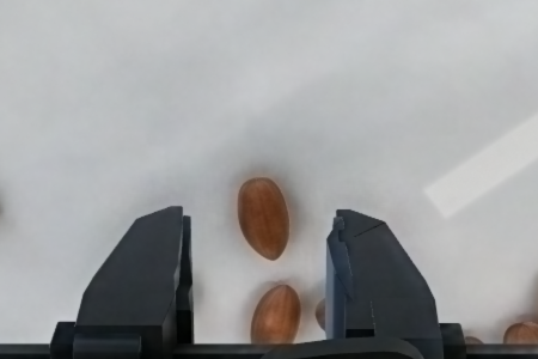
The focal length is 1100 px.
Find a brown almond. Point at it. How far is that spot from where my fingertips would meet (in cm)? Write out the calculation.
Where the fingertips would meet: pixel (261, 263), depth ≈ 22.2 cm
Brown almond: pixel (260, 233), depth ≈ 23.8 cm
Forward = object depth - fingertip depth = 23.8 - 22.2 = 1.6 cm
Right of the fingertips ≈ 0.0 cm
Down from the fingertips ≈ -0.4 cm
Straight-line distance = √(forward² + right² + down²) = √(1.6² + 0.0² + (-0.4)²) = 1.6 cm
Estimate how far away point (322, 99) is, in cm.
23.4
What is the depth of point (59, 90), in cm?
23.5
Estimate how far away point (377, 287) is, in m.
0.19
